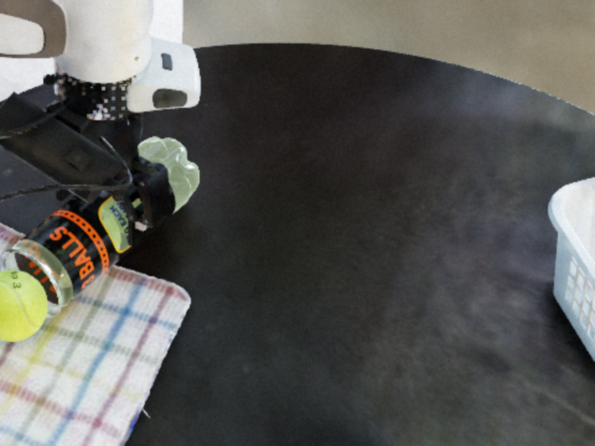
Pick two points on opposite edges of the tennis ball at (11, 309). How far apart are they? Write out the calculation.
Real size ~ 6.6 cm
Edge pixels: (11, 270), (11, 341)
Size in pixels = 341 - 270 = 71 px
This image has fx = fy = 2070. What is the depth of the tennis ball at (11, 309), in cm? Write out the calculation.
Depth = focal length * real size / size in pixels = 2070 * 6.6 / 71 = 192.4 cm
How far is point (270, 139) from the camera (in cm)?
213.5
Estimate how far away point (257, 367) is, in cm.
193.4
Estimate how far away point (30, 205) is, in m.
2.070
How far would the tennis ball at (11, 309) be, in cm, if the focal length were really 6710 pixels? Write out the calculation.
Depth = focal length * real size / size in pixels = 6710 * 6.6 / 71 = 623.7 cm
